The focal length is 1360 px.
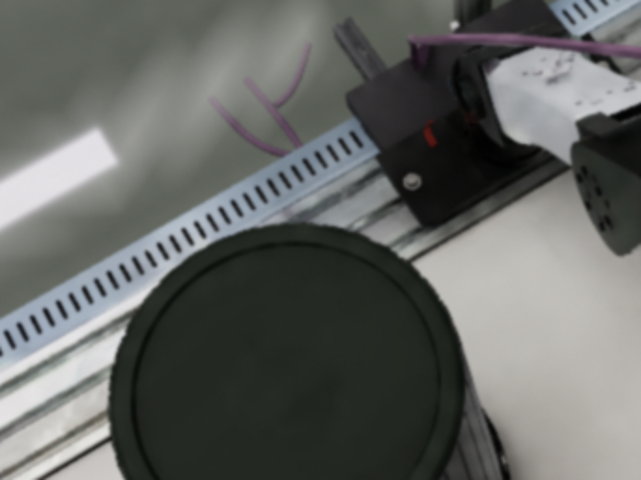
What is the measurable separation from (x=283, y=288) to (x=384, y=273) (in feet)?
0.178

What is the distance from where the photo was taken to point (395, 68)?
3.552 ft

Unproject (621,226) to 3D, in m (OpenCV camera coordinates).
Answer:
(0.148, -0.006, 0.666)

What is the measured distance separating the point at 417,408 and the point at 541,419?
30.0cm

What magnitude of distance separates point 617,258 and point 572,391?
0.358 ft

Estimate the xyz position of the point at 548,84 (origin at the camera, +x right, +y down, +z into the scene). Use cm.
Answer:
(13.8, -9.4, 81.5)

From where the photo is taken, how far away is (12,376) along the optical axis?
1031 millimetres

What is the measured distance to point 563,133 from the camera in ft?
2.591

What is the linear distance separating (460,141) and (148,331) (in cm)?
39.6

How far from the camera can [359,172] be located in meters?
1.067

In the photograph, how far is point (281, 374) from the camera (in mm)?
711

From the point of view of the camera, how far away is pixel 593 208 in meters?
0.704

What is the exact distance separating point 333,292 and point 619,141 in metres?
0.172

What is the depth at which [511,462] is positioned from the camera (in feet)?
3.157

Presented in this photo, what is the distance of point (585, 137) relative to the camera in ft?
2.307

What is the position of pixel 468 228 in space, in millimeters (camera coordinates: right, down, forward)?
(114, -9, 1047)

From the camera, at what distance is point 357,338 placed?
2.340 ft

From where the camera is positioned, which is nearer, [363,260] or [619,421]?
[363,260]

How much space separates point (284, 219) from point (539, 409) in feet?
0.801
